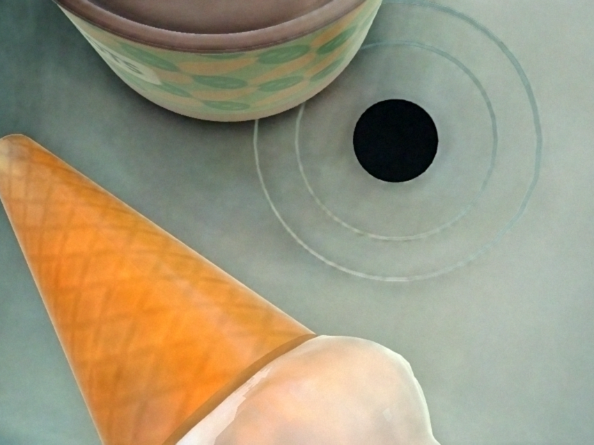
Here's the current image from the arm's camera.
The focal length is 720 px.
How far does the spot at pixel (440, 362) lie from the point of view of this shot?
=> 150 mm
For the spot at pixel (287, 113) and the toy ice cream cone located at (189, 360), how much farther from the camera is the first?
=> 74 mm
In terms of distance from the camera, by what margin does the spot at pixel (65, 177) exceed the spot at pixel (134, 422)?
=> 20 mm
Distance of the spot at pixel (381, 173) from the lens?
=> 177 mm
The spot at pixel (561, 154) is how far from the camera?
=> 153 mm
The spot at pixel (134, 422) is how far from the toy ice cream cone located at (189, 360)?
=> 9 mm
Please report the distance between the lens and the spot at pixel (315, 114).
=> 154 mm
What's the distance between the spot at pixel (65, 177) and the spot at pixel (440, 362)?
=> 87 mm
